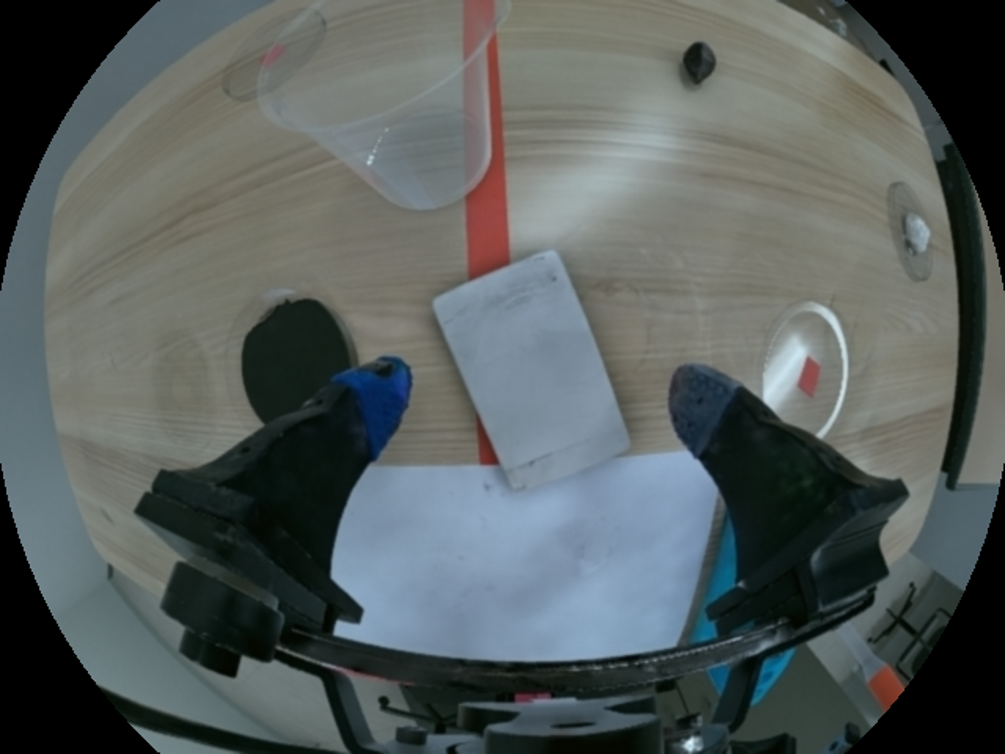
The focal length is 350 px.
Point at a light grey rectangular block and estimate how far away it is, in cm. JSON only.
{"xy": [536, 335], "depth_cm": 15.3}
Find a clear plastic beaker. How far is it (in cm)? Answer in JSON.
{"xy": [410, 106], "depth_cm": 7.0}
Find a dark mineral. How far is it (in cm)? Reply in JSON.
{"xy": [694, 57], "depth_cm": 12.2}
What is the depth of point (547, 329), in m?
0.152
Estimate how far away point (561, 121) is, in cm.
14.9
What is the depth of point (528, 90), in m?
0.146
